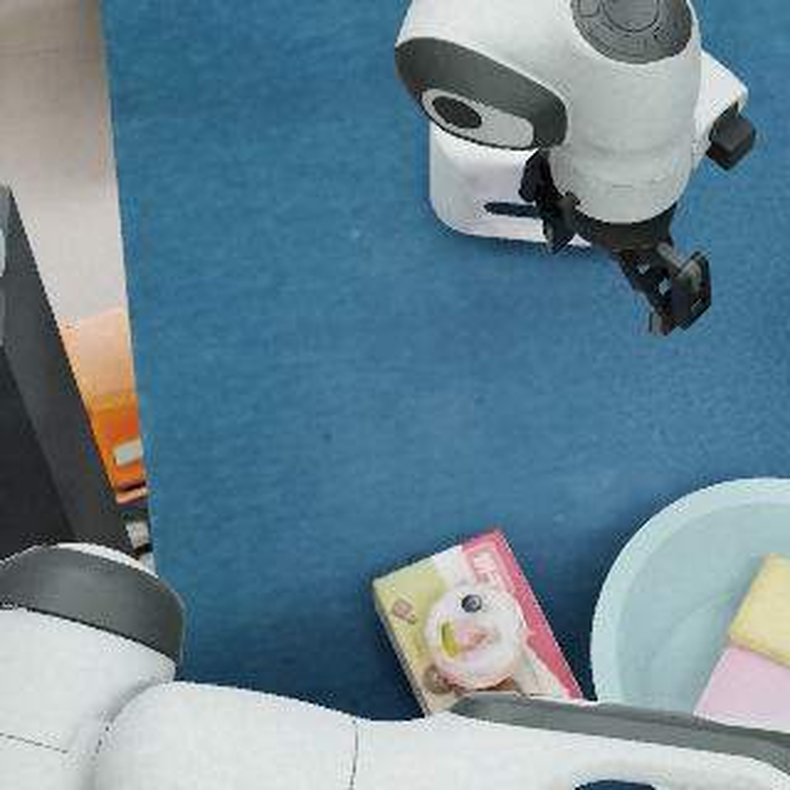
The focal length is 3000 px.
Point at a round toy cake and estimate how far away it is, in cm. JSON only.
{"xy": [490, 625], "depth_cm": 207.0}
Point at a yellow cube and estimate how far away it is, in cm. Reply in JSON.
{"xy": [771, 615], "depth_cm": 208.7}
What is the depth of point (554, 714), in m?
1.487
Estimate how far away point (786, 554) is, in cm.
215.0
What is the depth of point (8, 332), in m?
2.295
